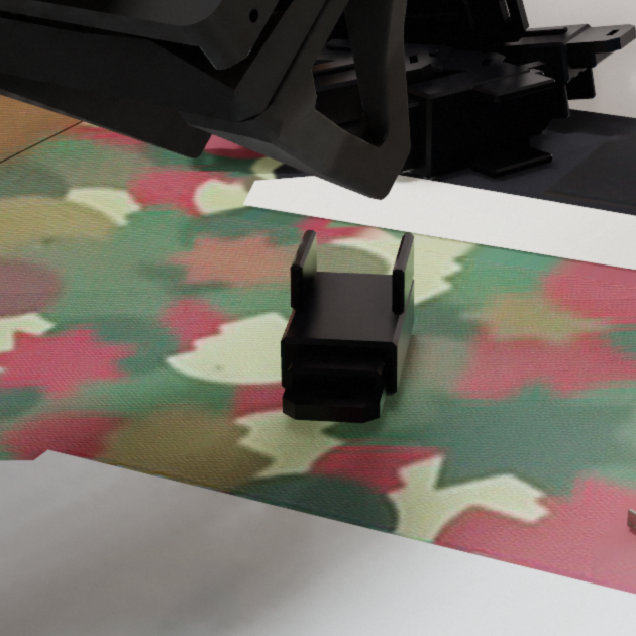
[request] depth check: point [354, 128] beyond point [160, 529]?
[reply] Yes.
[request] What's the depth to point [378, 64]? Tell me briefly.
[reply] It's roughly 415 mm from the lens.
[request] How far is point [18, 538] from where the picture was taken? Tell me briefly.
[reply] Approximately 415 mm.
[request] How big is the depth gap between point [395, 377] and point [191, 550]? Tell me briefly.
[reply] Around 65 mm deeper.
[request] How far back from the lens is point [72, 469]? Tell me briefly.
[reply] It's 444 mm away.
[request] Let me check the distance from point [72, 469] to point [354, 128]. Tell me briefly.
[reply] 220 mm
